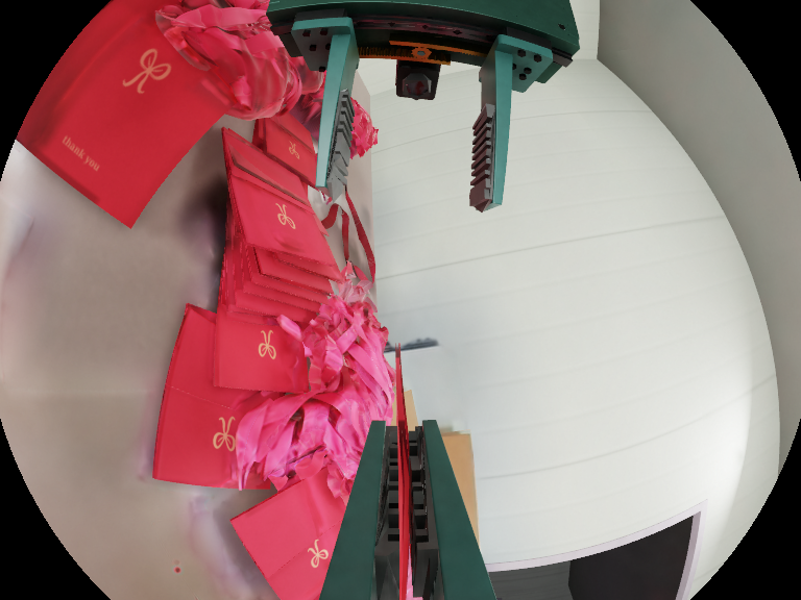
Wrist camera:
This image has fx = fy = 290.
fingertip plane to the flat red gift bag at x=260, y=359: 18 cm
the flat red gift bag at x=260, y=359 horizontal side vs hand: Left
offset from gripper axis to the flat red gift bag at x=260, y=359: 14 cm to the left / 4 cm down
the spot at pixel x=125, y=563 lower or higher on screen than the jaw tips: Lower
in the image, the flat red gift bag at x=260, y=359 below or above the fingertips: Above
